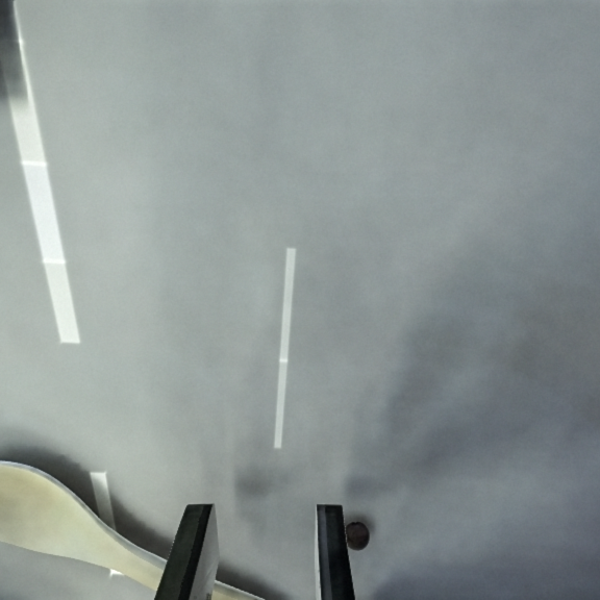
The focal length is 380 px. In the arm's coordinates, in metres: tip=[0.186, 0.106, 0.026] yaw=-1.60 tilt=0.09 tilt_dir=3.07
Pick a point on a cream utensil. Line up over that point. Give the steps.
Cream utensil: at (35, 517)
Going straight down, the gripper lands at: (268, 487)
Error right in the image ≈ -0.072 m
Error up in the image ≈ -0.009 m
Image right, in the arm's axes = (cos(yaw), sin(yaw)) = (cos(-1.60), sin(-1.60)) = (-0.029, -1.000)
Image up, in the arm's axes = (-sin(yaw), cos(yaw)) = (1.000, -0.029)
Move = error right * image right + error up * image up = -0.072 * (-0.029, -1.000) + (-0.009) * (1.000, -0.029) = (-0.007, 0.072) m
Target = tip + move = (0.186, 0.106) + (-0.007, 0.072) = (0.179, 0.178) m
Distance to move = sqrt((-0.007)^2 + 0.072^2) = 0.072 m
Lined up before the move (within 0.02 m)? 0.072 >= 0.02, so no
